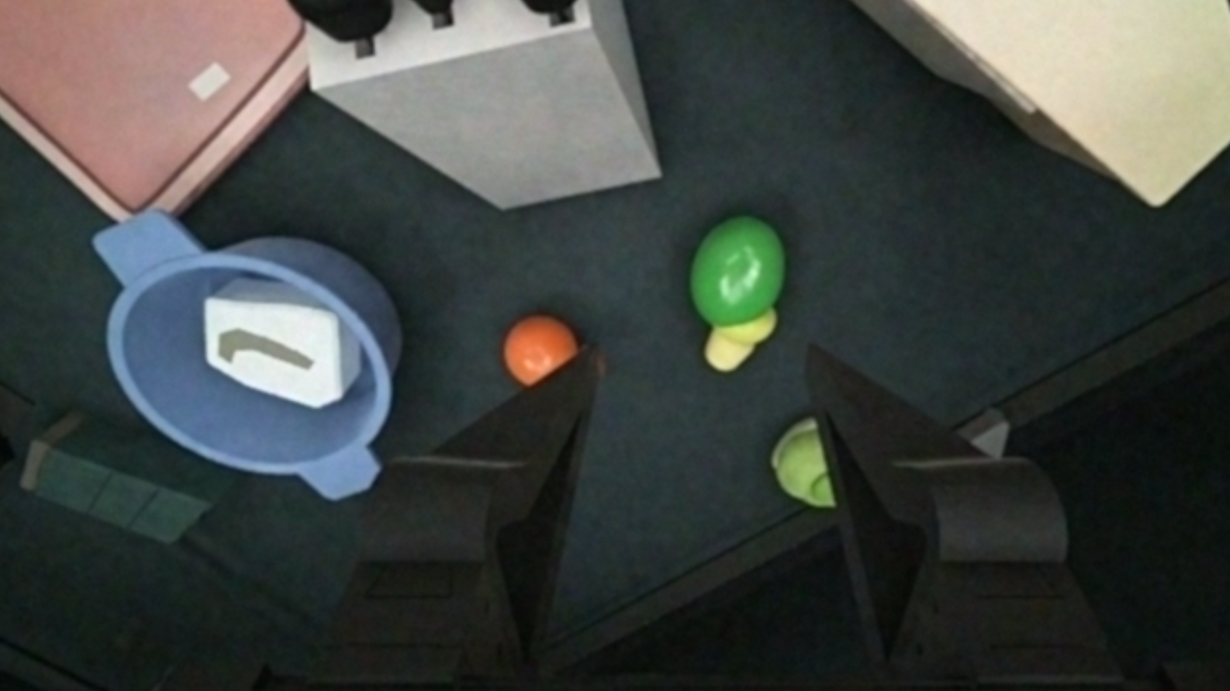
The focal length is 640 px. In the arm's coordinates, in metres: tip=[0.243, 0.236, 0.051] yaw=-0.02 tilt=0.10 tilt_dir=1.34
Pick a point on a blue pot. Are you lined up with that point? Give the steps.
Blue pot: at (141, 322)
Where the gripper would land: (689, 186)
Error right in the image: about -0.239 m
Error up in the image: about -0.048 m
Image right, in the arm's axes = (cos(yaw), sin(yaw)) = (cos(-0.02), sin(-0.02)) = (1.000, -0.020)
Image up, in the arm's axes = (-sin(yaw), cos(yaw)) = (0.020, 1.000)
Move = error right * image right + error up * image up = -0.239 * (1.000, -0.020) + (-0.048) * (0.020, 1.000) = (-0.240, -0.043) m
New position = tip + move = (0.243, 0.236) + (-0.240, -0.043) = (0.003, 0.193) m
Length of the move = sqrt((-0.240)^2 + (-0.043)^2) = 0.244 m
Lined up (within 0.02 m)? 0.244 >= 0.02, so no
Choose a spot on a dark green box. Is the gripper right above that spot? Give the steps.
Dark green box: at (111, 462)
Where the gripper would land: (689, 186)
Error right in the image: about -0.299 m
Error up in the image: about -0.139 m
Image right, in the arm's axes = (cos(yaw), sin(yaw)) = (cos(-0.02), sin(-0.02)) = (1.000, -0.020)
Image up, in the arm's axes = (-sin(yaw), cos(yaw)) = (0.020, 1.000)
Move = error right * image right + error up * image up = -0.299 * (1.000, -0.020) + (-0.139) * (0.020, 1.000) = (-0.302, -0.133) m
New position = tip + move = (0.243, 0.236) + (-0.302, -0.133) = (-0.059, 0.103) m
Length of the move = sqrt((-0.302)^2 + (-0.133)^2) = 0.330 m
Lined up (within 0.02 m)? 0.330 >= 0.02, so no
